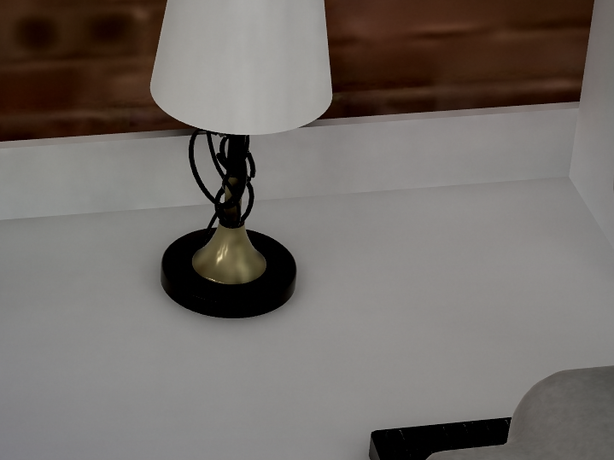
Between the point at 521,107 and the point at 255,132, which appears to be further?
the point at 521,107

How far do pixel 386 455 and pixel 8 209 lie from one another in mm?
511

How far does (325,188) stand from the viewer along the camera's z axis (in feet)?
8.567

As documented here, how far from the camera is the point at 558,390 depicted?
161.2 centimetres

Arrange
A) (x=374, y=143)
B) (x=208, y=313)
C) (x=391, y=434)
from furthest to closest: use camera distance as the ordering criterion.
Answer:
(x=374, y=143) → (x=208, y=313) → (x=391, y=434)

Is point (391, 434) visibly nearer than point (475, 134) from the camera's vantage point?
Yes

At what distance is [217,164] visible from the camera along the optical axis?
2.413 metres

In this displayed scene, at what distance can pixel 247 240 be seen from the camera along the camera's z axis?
2.446 meters

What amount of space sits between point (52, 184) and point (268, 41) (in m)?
0.361

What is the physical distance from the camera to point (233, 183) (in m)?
2.407

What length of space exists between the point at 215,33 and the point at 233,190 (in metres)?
0.195

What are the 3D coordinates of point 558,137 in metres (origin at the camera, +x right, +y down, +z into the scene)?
(0.253, -0.093, 2.649)

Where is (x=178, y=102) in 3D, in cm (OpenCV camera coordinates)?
(-11.3, -11.2, 230.8)

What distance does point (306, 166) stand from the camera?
102.07 inches

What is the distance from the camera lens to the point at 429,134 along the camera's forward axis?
2.609m

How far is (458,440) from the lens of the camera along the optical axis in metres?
2.251

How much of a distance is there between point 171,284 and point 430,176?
33.7cm
